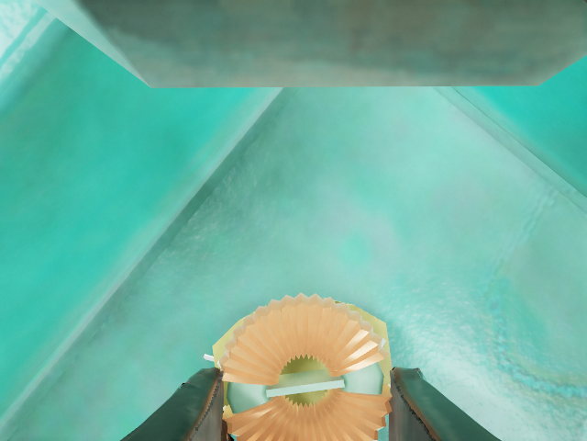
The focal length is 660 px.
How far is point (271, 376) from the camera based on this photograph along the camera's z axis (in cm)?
10.9

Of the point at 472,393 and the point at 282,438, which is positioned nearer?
the point at 282,438

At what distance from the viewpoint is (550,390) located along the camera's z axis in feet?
0.438

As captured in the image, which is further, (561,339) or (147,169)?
(561,339)

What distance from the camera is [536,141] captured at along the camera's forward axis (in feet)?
0.419

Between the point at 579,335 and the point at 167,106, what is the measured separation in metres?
0.094

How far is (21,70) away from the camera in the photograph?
0.222 feet

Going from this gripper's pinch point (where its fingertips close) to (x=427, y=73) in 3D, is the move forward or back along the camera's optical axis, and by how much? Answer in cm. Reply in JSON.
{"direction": "back", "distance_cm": 8.9}

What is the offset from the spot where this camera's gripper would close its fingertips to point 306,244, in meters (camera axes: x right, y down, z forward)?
(0.001, -0.026, 0.022)

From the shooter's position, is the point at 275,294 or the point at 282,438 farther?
the point at 275,294

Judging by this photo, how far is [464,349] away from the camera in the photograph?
5.30 inches

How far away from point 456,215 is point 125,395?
0.257 feet

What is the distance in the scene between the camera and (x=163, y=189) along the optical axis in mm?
120

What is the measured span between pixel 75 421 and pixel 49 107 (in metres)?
0.085

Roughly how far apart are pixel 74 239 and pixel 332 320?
4.4 centimetres

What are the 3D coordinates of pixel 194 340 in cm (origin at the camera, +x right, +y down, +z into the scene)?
(-2.1, 2.5, 13.7)

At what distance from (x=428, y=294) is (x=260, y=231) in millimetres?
37

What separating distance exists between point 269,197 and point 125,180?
0.130 ft

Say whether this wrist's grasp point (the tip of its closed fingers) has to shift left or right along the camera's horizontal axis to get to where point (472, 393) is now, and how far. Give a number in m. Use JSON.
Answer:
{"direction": "right", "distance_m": 0.034}

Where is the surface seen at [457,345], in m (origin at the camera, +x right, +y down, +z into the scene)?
(0.034, 0.026, 0.135)

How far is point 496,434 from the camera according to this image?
13.4 cm

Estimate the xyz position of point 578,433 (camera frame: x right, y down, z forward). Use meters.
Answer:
(0.058, 0.043, 0.133)

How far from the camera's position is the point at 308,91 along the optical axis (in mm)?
138

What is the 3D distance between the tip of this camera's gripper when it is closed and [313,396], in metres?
0.007

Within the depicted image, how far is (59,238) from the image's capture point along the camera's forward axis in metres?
0.099
